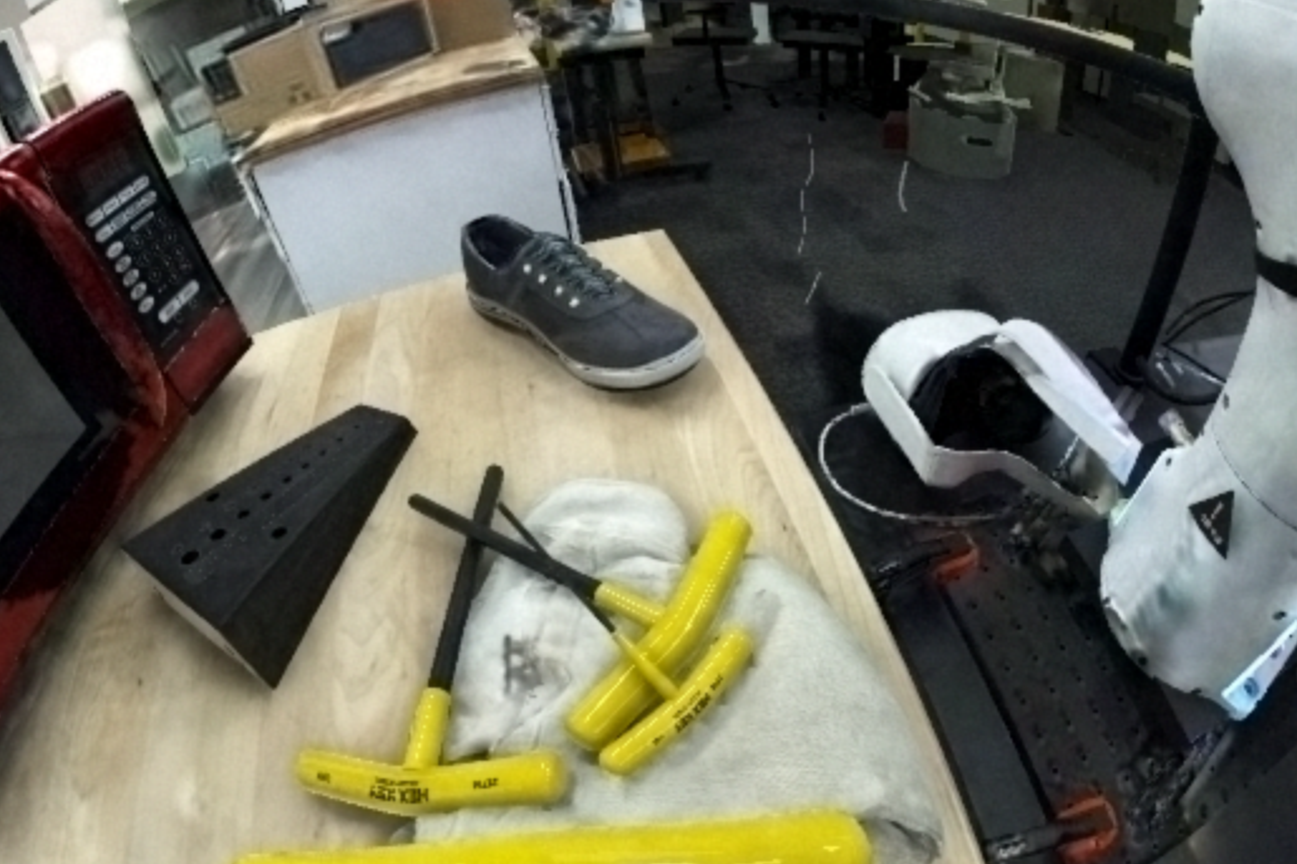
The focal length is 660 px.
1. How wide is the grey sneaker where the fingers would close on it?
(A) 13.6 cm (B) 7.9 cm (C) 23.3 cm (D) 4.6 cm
(B) 7.9 cm
